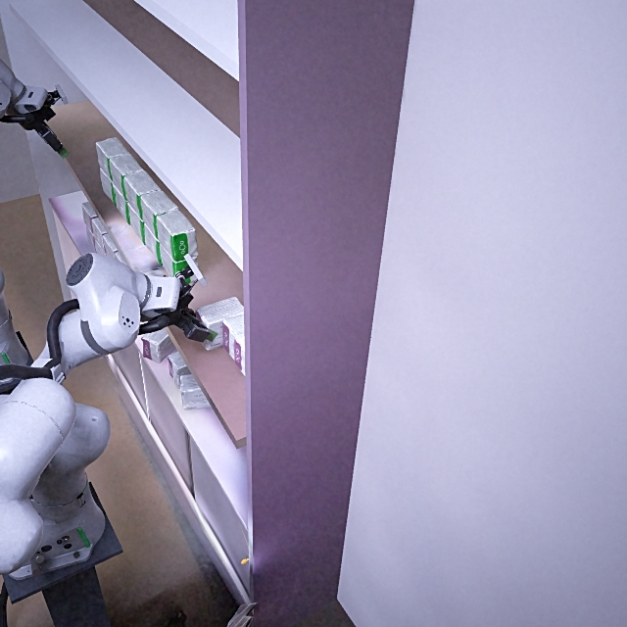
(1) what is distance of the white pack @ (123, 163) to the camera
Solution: 1.88 metres
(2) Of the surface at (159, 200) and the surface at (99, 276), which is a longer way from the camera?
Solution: the surface at (159, 200)
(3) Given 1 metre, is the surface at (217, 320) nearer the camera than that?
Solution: no
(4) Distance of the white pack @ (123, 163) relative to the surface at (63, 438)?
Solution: 0.96 metres
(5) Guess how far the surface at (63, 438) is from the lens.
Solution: 1.12 metres
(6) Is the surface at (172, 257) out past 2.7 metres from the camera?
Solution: no
